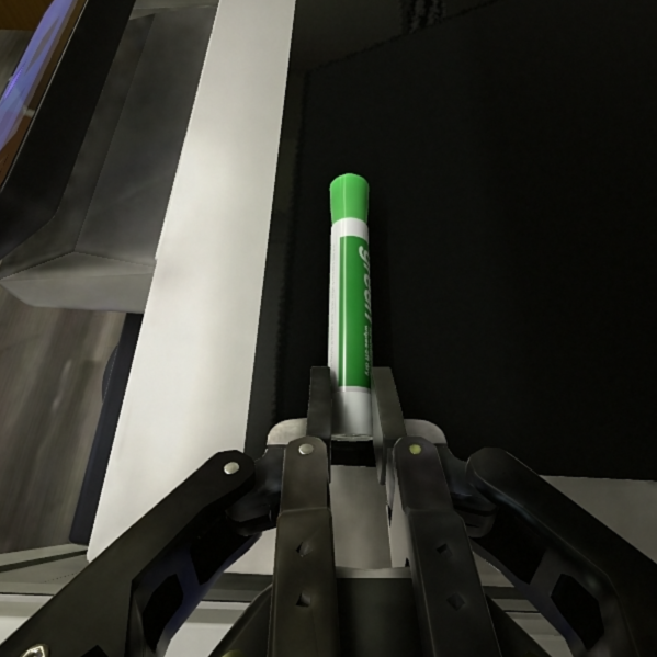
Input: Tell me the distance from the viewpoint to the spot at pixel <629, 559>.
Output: About 7.9 cm from the camera.
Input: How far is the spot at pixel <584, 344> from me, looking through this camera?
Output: Depth: 17.4 cm.
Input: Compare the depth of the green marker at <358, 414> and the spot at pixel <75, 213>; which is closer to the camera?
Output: Going with the green marker at <358, 414>.
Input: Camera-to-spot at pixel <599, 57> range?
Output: I'd say 25.5 cm.
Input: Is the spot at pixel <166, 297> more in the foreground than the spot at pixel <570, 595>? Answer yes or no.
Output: No.
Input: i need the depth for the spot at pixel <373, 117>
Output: I'd estimate 23.0 cm.
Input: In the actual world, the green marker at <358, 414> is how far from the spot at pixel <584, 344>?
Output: roughly 11.1 cm
